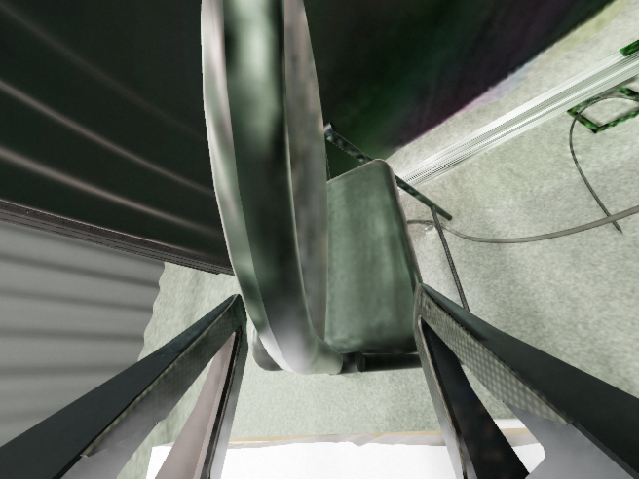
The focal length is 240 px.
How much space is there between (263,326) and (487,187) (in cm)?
85.4

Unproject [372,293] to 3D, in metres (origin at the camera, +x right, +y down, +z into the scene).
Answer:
(0.087, 0.086, 0.389)

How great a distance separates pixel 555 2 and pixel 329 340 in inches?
33.86

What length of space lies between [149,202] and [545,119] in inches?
52.68

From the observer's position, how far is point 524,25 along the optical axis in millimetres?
522

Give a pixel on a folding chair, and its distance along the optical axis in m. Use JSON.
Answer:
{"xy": [289, 217], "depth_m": 0.070}

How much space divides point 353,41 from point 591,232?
2.363 ft

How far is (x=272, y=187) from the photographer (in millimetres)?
62

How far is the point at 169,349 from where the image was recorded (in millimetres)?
64

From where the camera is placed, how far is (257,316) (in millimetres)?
81

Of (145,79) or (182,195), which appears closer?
(145,79)

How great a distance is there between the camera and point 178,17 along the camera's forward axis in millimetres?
526

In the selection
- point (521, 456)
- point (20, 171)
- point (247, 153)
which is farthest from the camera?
point (20, 171)

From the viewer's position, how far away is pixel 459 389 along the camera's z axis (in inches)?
3.00

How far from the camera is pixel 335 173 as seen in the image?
93.0 cm

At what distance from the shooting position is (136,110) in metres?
0.685

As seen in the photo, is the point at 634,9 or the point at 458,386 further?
the point at 634,9

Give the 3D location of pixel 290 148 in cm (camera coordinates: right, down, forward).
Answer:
(-1.2, -3.9, 10.1)
